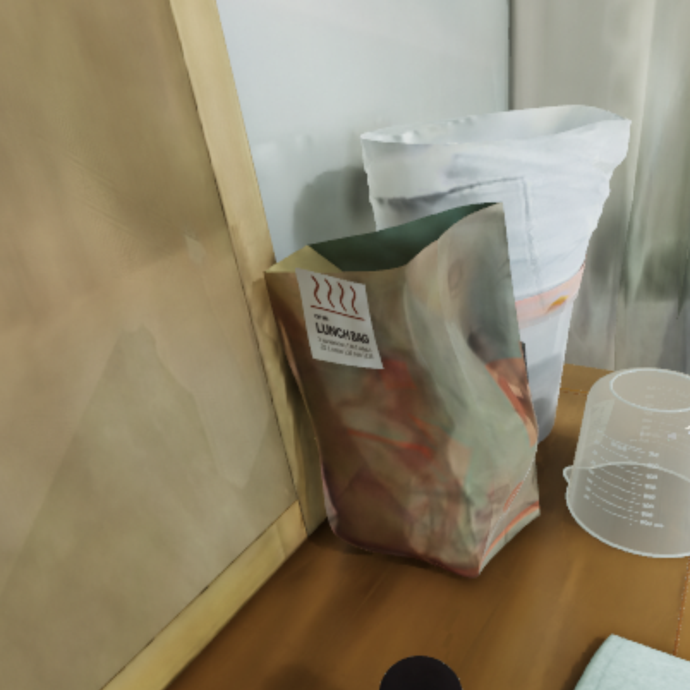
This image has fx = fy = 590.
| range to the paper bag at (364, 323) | 41.2 centimeters. |
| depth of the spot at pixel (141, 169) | 38.3 centimeters. |
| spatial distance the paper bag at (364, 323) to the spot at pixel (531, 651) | 26.2 centimeters. |
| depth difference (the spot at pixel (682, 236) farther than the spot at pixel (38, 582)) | 69.9 centimeters. |
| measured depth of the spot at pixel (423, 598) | 47.1 centimeters. |
